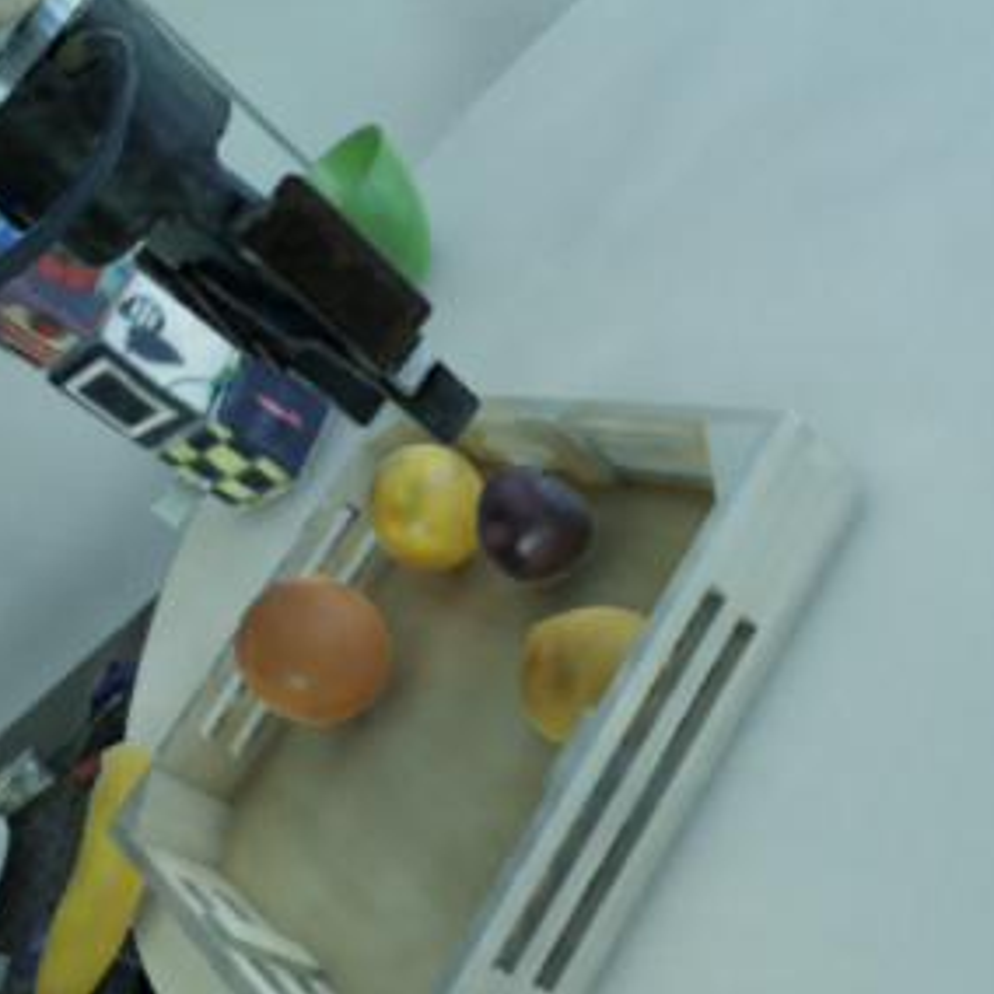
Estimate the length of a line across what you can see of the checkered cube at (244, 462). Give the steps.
Physical size ≈ 7.1 cm
Edge pixels: (196, 423), (279, 490)
Size in the image = √((279 - 196)² + (490 - 423)²) = 107 px
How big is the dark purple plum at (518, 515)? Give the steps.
Physical size ≈ 5.3 cm
Edge pixels: (486, 483), (573, 570)
Size in the image = √((573 - 486)² + (570 - 483)²) = 123 px
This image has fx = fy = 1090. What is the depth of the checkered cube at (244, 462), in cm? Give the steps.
Depth = focal length × physical size / size in the image = 1090 × 7.1 / 107 = 72.3 cm
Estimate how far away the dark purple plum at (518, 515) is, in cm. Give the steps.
Depth = focal length × physical size / size in the image = 1090 × 5.3 / 123 = 47.0 cm
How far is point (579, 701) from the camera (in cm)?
39.6
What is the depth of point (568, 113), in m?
0.80
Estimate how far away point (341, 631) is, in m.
0.51
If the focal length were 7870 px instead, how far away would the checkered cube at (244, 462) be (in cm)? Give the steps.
Depth = focal length × physical size / size in the image = 7870 × 7.1 / 107 = 522.2 cm
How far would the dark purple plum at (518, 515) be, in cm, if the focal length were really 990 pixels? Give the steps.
Depth = focal length × physical size / size in the image = 990 × 5.3 / 123 = 42.7 cm
